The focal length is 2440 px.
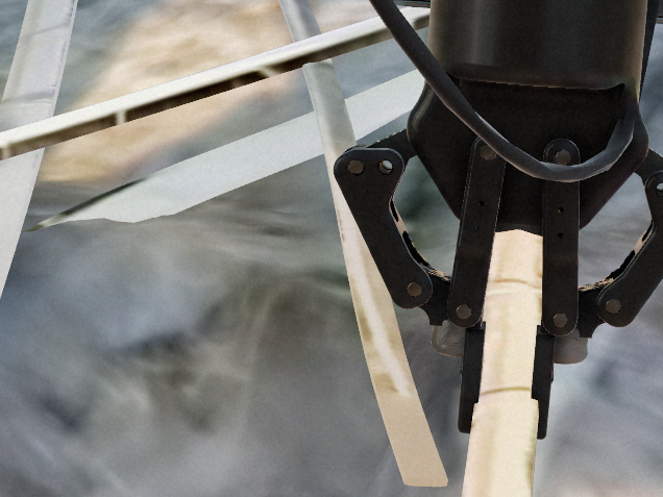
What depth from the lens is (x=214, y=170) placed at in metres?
1.246

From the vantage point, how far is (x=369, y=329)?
105.4 cm

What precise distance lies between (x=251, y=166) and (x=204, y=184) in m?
0.034

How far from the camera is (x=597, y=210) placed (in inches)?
33.65

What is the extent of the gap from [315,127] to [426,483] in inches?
15.23

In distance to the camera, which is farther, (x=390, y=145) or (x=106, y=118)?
(x=106, y=118)

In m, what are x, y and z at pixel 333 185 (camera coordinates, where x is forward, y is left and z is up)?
(1.182, -0.001, 0.030)

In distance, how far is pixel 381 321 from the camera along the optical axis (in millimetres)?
1062

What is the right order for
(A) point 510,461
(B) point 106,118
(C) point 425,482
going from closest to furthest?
(A) point 510,461 < (C) point 425,482 < (B) point 106,118

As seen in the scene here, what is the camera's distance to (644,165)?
854mm

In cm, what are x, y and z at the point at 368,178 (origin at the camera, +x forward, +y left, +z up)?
(85.5, -1.3, 2.4)

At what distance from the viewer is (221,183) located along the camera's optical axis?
4.062 ft

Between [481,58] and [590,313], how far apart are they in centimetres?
10.2

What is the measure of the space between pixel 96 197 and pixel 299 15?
23.5cm

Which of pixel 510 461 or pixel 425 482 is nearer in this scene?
pixel 510 461

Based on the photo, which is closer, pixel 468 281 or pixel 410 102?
pixel 468 281

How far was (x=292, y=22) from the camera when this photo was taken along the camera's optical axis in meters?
1.381

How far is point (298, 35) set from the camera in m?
1.360

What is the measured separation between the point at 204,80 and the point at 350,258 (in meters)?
0.222

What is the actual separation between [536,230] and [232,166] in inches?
16.43

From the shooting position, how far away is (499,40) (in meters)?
0.822

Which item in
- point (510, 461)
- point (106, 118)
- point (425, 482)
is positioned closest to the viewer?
point (510, 461)

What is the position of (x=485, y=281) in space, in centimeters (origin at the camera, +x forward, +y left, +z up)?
(85.6, -5.4, -1.2)
